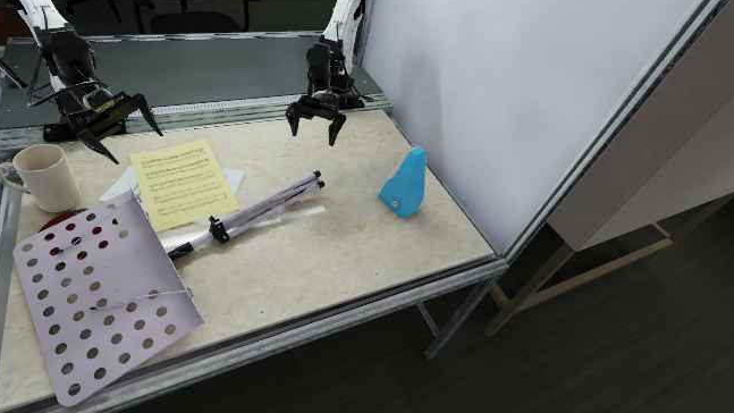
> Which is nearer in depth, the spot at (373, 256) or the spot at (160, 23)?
The spot at (373, 256)
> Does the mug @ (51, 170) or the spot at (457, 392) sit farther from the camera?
The spot at (457, 392)
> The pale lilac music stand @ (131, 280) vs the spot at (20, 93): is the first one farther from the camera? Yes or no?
No
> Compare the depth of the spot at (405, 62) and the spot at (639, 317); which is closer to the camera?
The spot at (405, 62)
